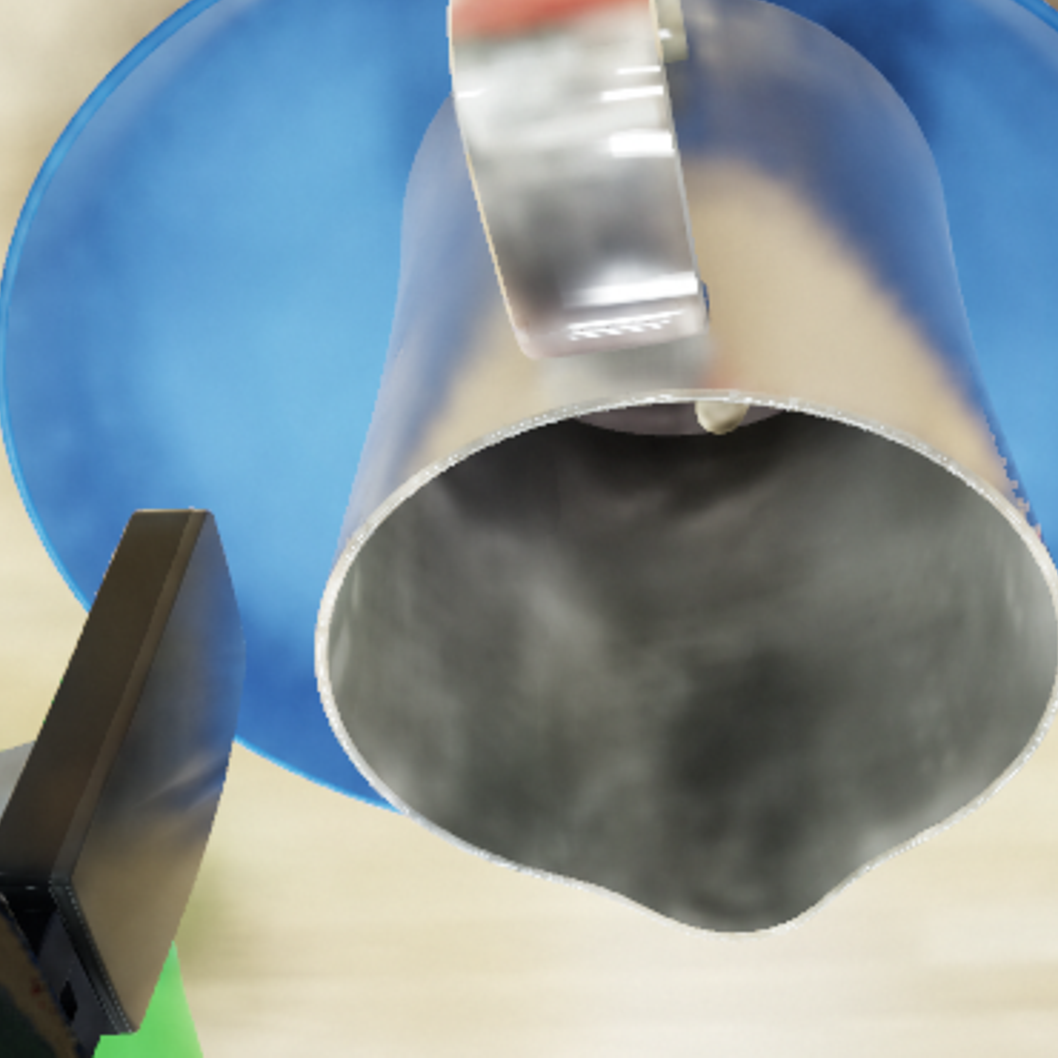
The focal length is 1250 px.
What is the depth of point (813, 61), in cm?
14.8
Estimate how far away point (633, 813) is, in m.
0.144
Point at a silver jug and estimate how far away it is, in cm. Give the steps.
Position in the image: (587, 690)
Edge pixels: (639, 912), (821, 26)
Size in pixels = √((821 − 639)² + (912 − 26)²) = 904 px
True size ≈ 10.5 cm
Distance from the camera = focal length × true size ÷ size in pixels = 1250 × 10.5 ÷ 904 = 14.5 cm
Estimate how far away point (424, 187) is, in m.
0.154
